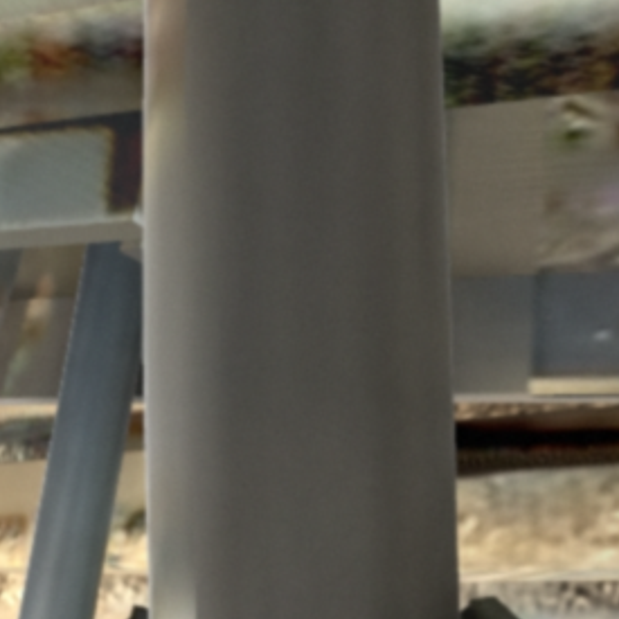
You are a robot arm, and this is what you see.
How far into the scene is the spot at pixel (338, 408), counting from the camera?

13 cm

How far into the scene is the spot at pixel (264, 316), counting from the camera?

13 cm

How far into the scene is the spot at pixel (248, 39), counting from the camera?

14 cm

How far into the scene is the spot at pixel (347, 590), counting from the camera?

12 cm

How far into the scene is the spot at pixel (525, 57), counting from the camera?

33 cm

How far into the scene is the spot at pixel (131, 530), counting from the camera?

79 cm

